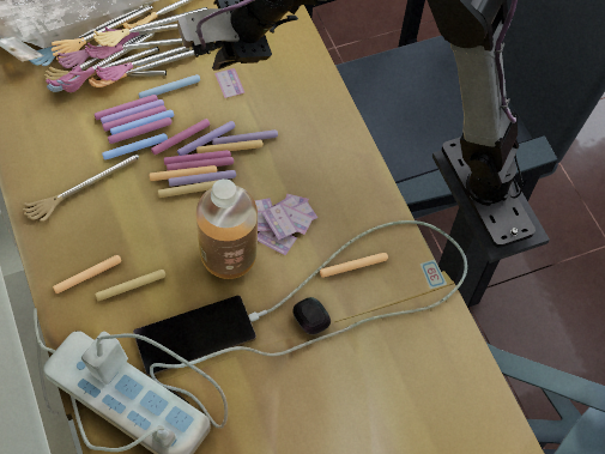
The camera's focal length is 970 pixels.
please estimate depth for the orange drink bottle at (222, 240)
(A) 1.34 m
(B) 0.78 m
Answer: A
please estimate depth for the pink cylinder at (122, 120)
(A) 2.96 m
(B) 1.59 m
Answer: B
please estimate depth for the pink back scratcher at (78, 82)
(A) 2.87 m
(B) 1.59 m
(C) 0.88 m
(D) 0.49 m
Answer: B
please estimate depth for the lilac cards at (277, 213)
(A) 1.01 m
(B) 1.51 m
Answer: B
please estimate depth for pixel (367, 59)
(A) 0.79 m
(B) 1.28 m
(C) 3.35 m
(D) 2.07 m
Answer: D
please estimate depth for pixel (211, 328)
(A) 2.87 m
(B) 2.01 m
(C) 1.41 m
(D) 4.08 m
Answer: C
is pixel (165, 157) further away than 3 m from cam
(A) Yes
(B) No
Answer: B
